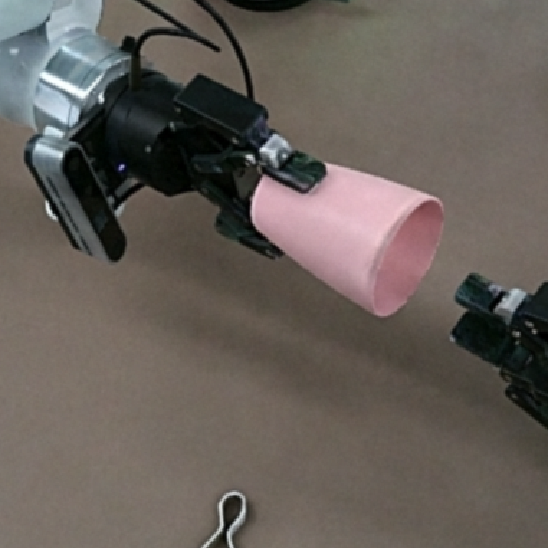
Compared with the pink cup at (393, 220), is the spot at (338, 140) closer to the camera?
no
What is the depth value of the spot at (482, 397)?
1016 mm
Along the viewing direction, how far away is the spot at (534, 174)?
1127 mm
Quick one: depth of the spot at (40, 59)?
824 mm
